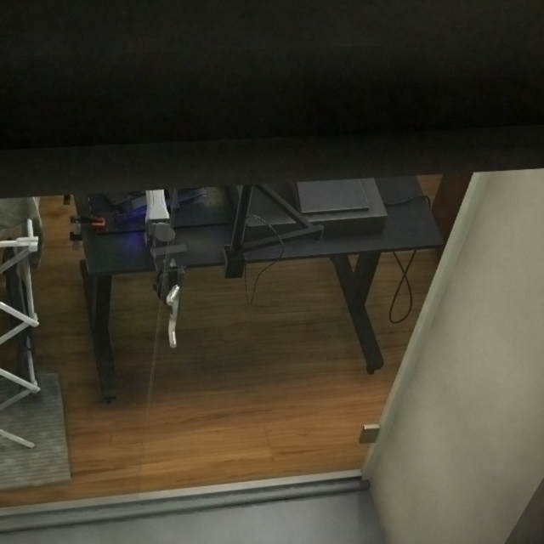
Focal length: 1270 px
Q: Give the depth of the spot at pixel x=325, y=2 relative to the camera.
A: About 6.9 ft.
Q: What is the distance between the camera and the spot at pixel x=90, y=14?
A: 6.6 ft from the camera.
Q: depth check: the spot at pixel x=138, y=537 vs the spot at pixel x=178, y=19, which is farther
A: The spot at pixel x=138, y=537 is farther.
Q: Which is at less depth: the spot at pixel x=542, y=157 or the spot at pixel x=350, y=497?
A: I'd say the spot at pixel x=542, y=157.
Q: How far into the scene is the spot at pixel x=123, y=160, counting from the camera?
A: It's about 6.1 ft away.
